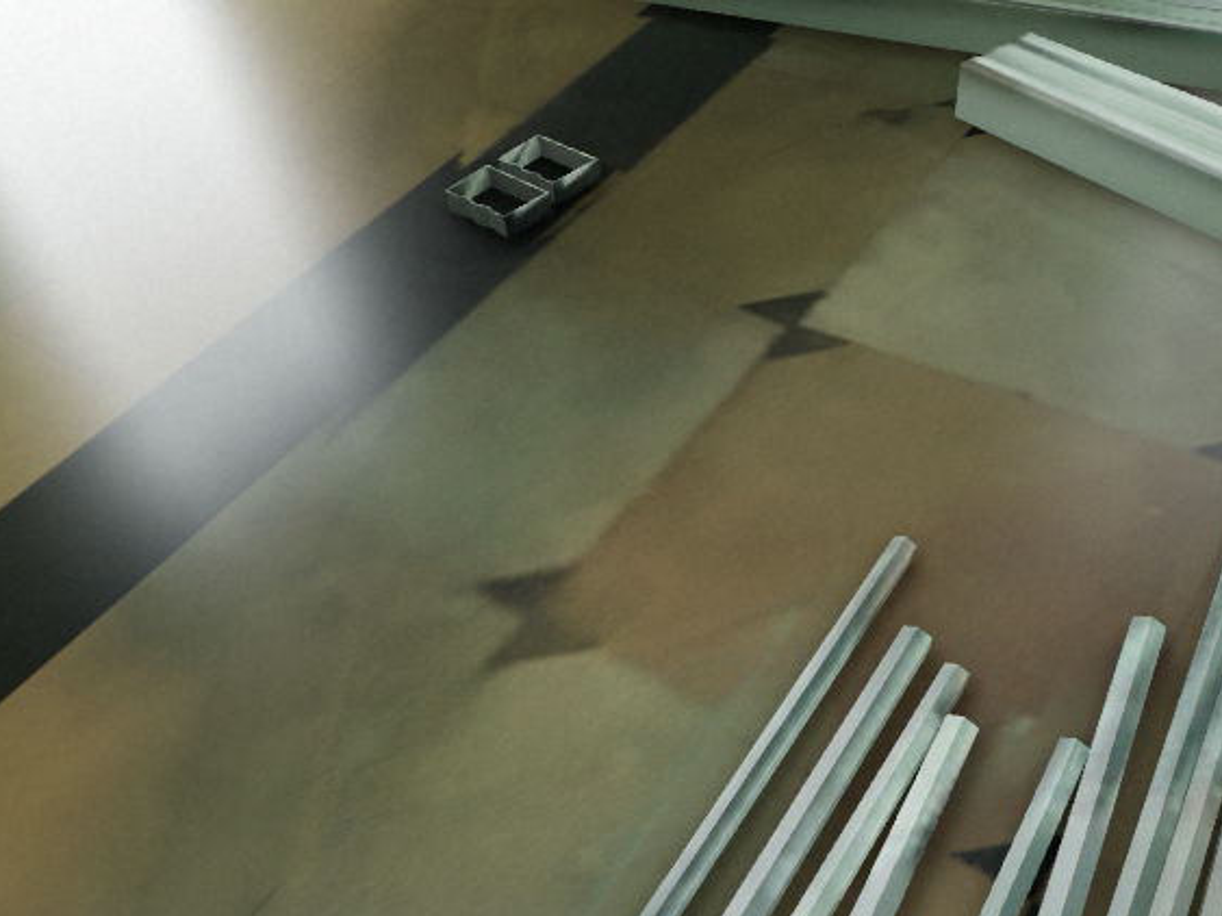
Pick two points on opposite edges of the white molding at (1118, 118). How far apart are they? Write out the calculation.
Real span ≈ 8.7 cm
Edge pixels: (1090, 179), (1139, 74)
Span in the image = √((1139 − 1090)² + (179 − 74)²) = 116 px
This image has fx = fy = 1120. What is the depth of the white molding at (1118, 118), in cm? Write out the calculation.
Depth = focal length × real span ÷ span in the image = 1120 × 8.7 ÷ 116 = 84.0 cm
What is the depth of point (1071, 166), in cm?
86.1
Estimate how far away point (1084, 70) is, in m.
0.869
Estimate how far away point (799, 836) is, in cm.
53.5
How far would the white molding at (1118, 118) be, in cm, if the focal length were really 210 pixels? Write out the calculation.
Depth = focal length × real span ÷ span in the image = 210 × 8.7 ÷ 116 = 15.7 cm
